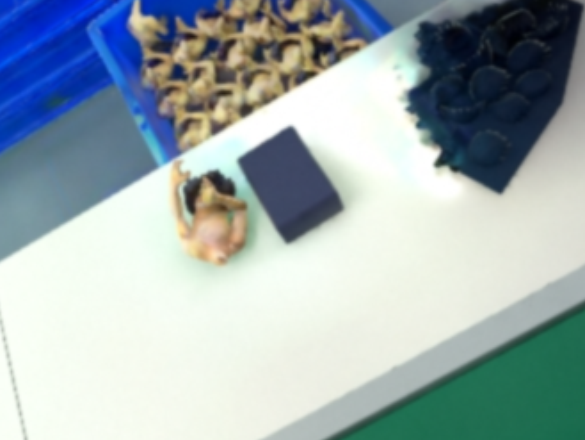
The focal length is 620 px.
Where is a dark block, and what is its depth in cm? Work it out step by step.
Pixel: (287, 166)
Edge pixels: (263, 141), (316, 226)
Span in the image = √((316 - 263)² + (226 - 141)²) = 100 px
Physical span ≈ 11.3 cm
Depth = focal length · physical span / span in the image = 620 · 11.3 / 100 = 70.1 cm
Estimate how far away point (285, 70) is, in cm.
112.0
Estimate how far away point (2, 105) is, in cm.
192.4
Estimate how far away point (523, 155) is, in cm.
61.7
